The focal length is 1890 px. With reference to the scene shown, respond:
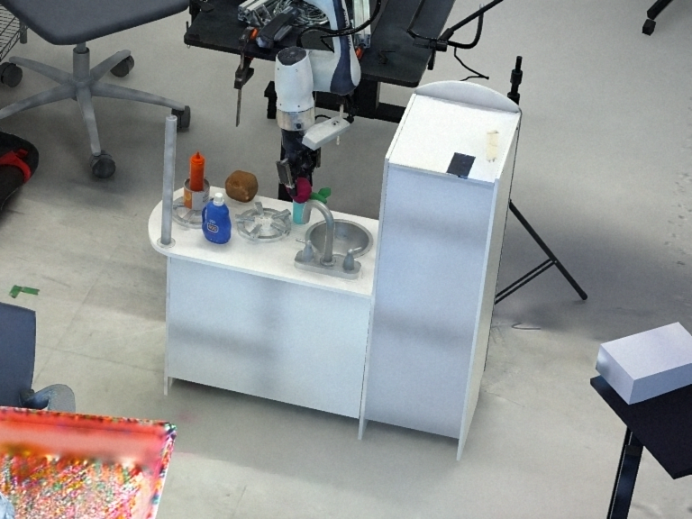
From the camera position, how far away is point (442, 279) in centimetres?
431.7

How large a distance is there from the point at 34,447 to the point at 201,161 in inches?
52.94

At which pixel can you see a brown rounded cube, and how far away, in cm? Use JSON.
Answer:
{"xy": [244, 183], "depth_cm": 459.6}

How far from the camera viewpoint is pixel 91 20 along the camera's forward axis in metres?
5.248

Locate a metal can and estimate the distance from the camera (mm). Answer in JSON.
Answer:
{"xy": [202, 200], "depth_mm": 4544}

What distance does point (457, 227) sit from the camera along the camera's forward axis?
4225 millimetres

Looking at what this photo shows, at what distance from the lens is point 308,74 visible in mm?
4325

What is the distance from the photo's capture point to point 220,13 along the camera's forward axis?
4.764 m

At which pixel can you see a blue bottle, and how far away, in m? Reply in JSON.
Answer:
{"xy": [221, 225], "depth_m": 4.455}

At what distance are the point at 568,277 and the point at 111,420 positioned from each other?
2.051m

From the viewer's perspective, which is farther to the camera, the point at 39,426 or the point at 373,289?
the point at 373,289

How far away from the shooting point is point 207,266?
445.6 cm

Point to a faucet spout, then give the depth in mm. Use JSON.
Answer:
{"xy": [305, 209], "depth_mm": 4410}

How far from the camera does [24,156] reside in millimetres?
5248

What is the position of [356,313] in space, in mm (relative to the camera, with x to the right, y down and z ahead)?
(24, 126, 4426)

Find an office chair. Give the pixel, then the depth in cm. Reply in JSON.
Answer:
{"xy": [44, 16], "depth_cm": 524.3}

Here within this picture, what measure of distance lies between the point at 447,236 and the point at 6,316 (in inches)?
41.85

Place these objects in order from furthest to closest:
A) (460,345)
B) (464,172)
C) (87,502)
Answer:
1. (460,345)
2. (464,172)
3. (87,502)

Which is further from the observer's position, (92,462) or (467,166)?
(467,166)

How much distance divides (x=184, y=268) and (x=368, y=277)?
441 millimetres

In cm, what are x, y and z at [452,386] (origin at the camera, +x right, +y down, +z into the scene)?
(25.4, 30.1, 448.7)

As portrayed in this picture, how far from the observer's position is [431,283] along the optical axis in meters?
4.330
